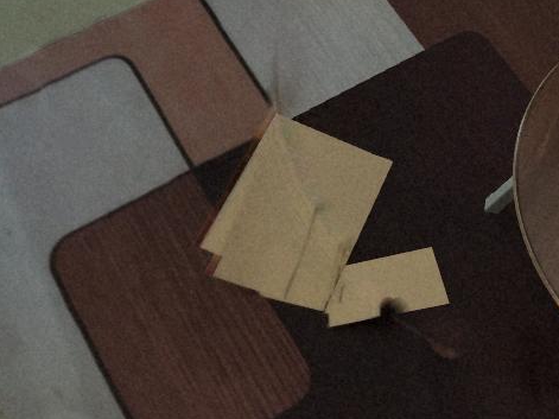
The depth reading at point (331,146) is 1.6 metres.
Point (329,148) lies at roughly 1.6 metres from the camera.
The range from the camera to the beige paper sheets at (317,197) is 1.6 metres.
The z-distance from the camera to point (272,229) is 1.6 metres.
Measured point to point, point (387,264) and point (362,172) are 0.2 metres apart.
